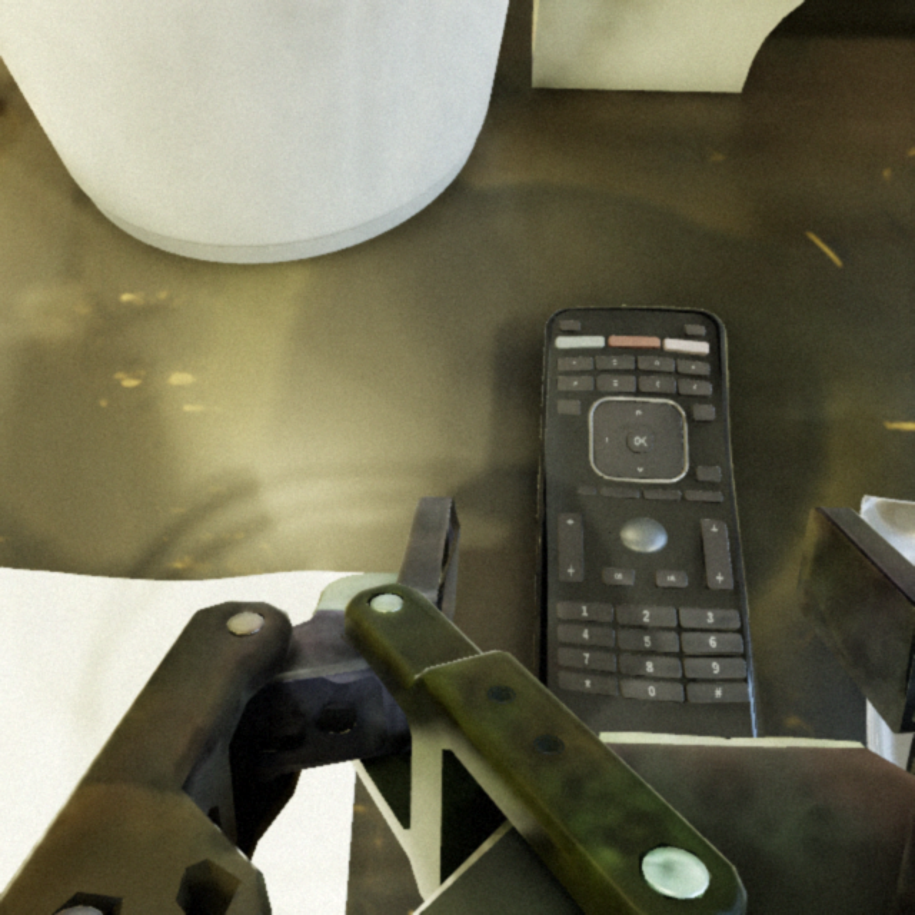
(1) aim check on the surface at (652, 402), tolerance 40 millimeters
A) No B) Yes
Solution: B) Yes
(2) aim check on the surface at (528, 160), tolerance 30 millimeters
A) No B) Yes
Solution: A) No
(3) Distance from the jaw tips to the surface at (652, 402) along the approach axis?
A) 77 millimeters B) 53 millimeters C) 36 millimeters
Solution: A) 77 millimeters
(4) I need to know whether the surface at (738, 42) is less than 100 millimeters from the hand's fingertips.
A) No B) Yes
Solution: A) No
(5) After going 84 millimeters forward, am I still short of the surface at (528, 160)?
A) No B) Yes
Solution: B) Yes
